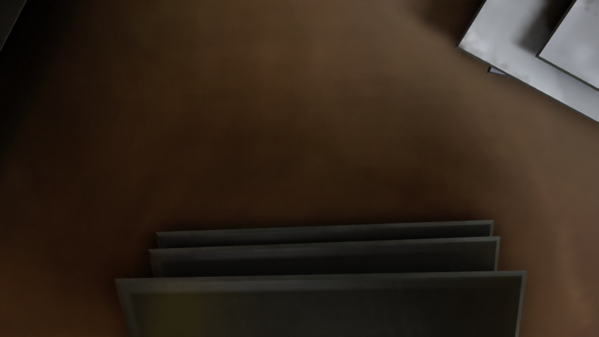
Estimate how far point (132,314) lies from point (481,316) in the physical scene. Roughly is fine.
5cm.

From where this photo was taken, how far away is point (589,106)? Roughly is fine.
8cm.

Depth estimate for point (86,28), please. Roughly is fine.
9cm.

need distance point (105,37) to point (589,106)
Roughly is fine.
7cm.

what is distance of point (105,37) to the camera
Roughly is fine.
9cm.

